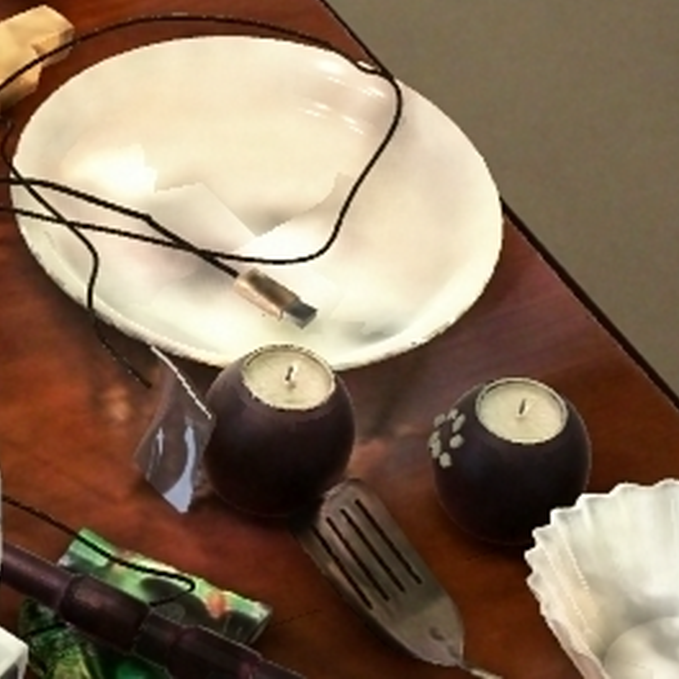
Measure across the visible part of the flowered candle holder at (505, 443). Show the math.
Physical size ≈ 7.1 cm
Opposite edges: (447, 512), (572, 403)
Size in the image = √((572 - 447)² + (512 - 403)²) = 166 px
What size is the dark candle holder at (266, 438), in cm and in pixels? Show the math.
Physical size ≈ 7.3 cm
Opposite edges: (272, 516), (286, 345)
Size in the image = √((286 - 272)² + (516 - 345)²) = 172 px
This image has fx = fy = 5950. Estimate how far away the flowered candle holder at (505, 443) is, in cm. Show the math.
Depth = focal length · physical size / size in the image = 5950 · 7.1 / 166 = 254.5 cm
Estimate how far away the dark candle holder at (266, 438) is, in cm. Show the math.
Depth = focal length · physical size / size in the image = 5950 · 7.3 / 172 = 252.5 cm
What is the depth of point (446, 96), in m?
4.004
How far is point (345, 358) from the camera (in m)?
2.586
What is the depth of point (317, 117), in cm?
273.7
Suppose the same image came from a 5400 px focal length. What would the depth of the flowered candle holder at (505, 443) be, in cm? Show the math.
Depth = focal length · physical size / size in the image = 5400 · 7.1 / 166 = 231.0 cm
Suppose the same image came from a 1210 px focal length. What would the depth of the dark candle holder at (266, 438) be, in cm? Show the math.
Depth = focal length · physical size / size in the image = 1210 · 7.3 / 172 = 51.4 cm
